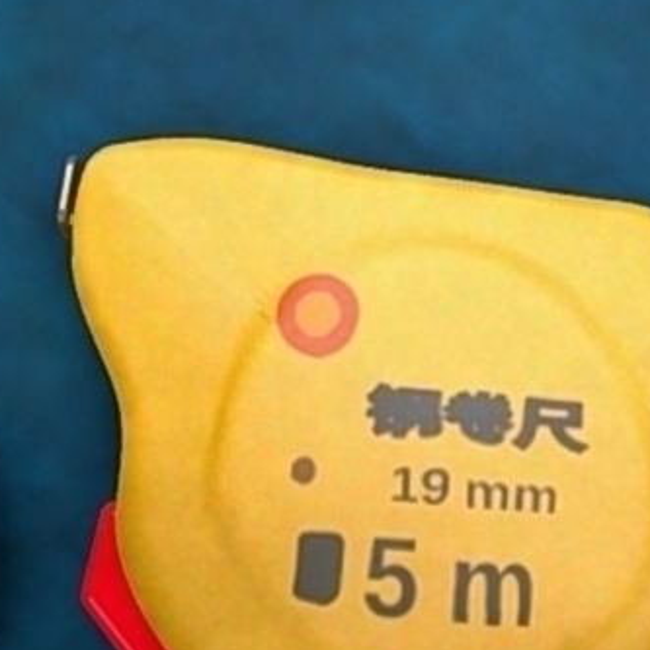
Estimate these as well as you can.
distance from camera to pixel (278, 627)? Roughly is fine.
~0.13 m
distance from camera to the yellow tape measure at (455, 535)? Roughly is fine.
~0.13 m
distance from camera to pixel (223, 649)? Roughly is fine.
~0.13 m
